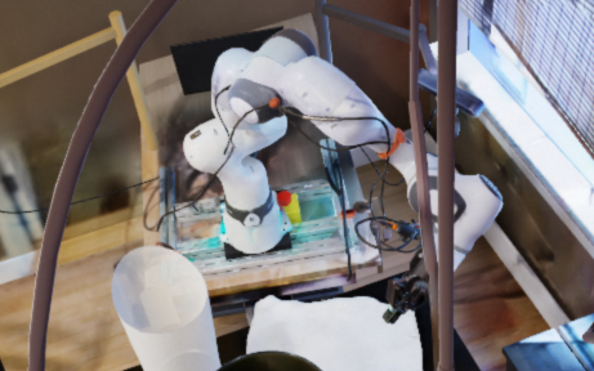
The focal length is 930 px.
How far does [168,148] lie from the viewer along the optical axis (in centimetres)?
274.4

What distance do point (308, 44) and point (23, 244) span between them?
1921 mm

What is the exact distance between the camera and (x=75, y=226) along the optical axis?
3.418 m

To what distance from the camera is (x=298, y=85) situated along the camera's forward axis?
5.718ft

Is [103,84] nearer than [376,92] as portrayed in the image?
Yes

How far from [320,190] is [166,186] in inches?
17.16

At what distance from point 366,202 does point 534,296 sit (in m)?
0.993

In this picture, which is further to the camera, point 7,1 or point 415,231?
point 7,1

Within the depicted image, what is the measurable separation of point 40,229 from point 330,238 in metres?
1.445

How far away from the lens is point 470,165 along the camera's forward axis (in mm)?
3438

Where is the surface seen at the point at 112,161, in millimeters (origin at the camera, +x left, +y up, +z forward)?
(656, 85, 3291)

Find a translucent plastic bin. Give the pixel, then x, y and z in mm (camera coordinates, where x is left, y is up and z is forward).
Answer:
[157, 300], at (311, -258, 2066)

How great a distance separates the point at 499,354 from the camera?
2977mm

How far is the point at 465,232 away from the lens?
180.4 cm

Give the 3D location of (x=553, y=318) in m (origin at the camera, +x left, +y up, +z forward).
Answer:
(-0.825, -0.429, 2.984)

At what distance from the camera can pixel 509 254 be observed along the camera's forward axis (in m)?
3.169

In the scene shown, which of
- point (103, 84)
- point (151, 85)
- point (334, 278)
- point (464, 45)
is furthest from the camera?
point (464, 45)

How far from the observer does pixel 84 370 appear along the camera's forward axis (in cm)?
311.4
